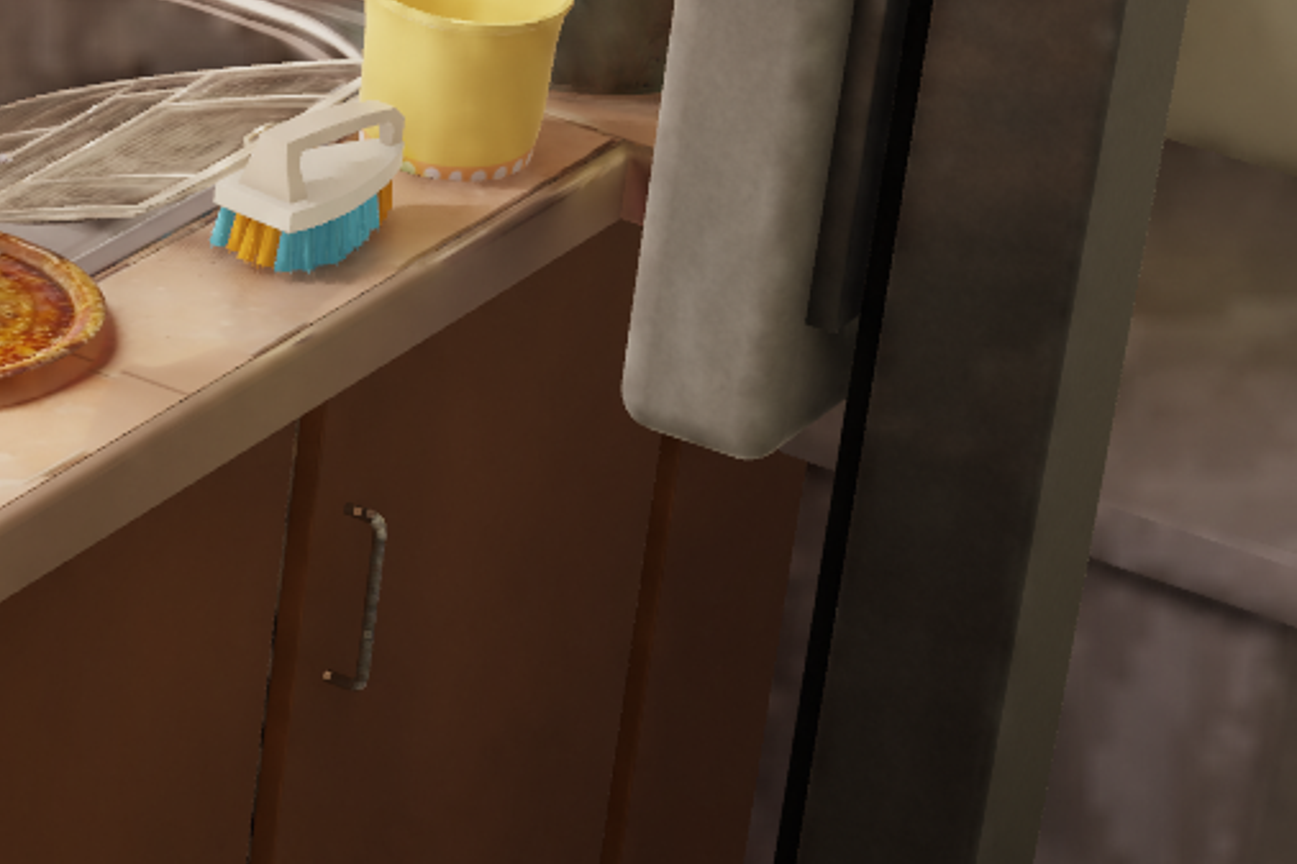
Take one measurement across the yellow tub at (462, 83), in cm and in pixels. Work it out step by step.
Real size ≈ 11.0 cm
Edge pixels: (362, 61), (553, 61)
Size in pixels = 553 - 362 = 191 px
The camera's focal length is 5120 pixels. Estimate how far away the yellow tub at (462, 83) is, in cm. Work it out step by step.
Depth = focal length × real size / size in pixels = 5120 × 11.0 / 191 = 294.9 cm
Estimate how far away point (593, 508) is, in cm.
327.4
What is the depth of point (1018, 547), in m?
2.62
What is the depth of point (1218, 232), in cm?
350.8
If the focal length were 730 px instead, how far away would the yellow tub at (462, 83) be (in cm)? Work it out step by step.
Depth = focal length × real size / size in pixels = 730 × 11.0 / 191 = 42.0 cm
